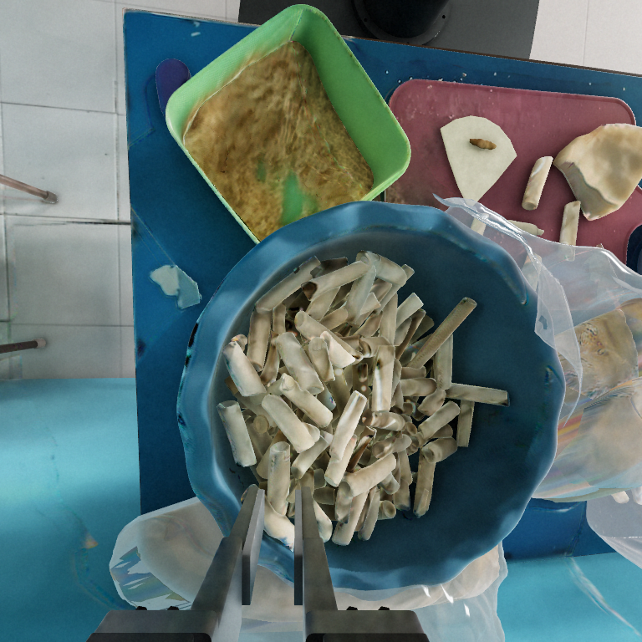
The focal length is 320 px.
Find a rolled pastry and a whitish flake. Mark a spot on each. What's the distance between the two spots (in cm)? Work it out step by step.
Rolled pastry: at (282, 456), depth ≈ 18.2 cm
Whitish flake: at (189, 295), depth ≈ 26.2 cm
Difference in the image plane ≈ 12.5 cm
Depth difference = 26.2 - 18.2 = 8.0 cm
Total distance = √(difference in the image plane² + depth difference²) = √(12.5² + 8.0²) = 14.8 cm
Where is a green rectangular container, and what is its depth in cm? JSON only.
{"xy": [353, 85], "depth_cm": 22.1}
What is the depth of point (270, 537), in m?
0.194
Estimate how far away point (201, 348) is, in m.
0.171
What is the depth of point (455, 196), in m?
0.283
